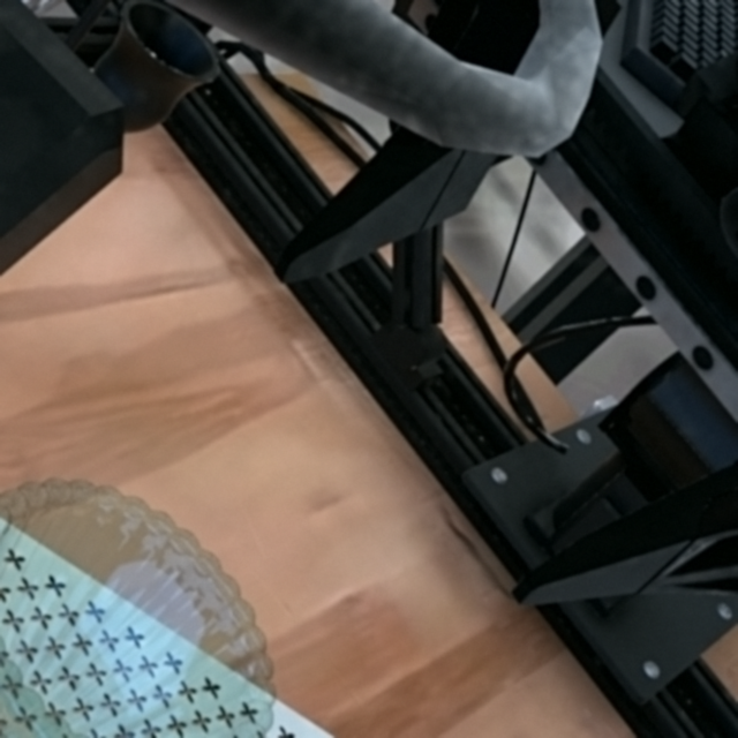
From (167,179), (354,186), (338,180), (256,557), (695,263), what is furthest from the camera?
(338,180)

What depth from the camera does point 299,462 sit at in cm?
81.7

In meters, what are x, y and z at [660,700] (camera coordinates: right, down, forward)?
(0.145, 0.165, 0.854)

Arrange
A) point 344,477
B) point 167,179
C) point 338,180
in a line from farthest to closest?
point 338,180 > point 167,179 > point 344,477

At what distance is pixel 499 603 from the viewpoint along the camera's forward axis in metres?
0.85

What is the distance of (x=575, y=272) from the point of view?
1.74 m

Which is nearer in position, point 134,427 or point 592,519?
point 134,427

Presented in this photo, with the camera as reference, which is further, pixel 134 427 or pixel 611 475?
pixel 611 475

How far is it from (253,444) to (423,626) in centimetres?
11.6

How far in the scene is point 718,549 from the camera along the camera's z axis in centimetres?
36.3

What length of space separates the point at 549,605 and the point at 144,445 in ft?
0.77

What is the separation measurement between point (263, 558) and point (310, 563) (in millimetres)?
28

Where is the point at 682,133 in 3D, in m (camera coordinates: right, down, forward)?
(0.070, -0.053, 0.383)

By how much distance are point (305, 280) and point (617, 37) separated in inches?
16.86

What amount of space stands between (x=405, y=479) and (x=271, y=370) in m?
0.09

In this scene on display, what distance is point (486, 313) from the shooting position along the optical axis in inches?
41.19

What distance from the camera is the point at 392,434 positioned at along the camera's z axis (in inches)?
34.93

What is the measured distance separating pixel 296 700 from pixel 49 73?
41.5 centimetres

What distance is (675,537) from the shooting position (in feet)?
1.10

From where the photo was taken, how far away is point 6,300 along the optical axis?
0.75 meters

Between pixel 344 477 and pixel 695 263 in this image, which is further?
pixel 344 477

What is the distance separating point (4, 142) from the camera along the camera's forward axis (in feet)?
1.10

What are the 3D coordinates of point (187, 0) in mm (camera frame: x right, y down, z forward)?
(-7, -14, 67)
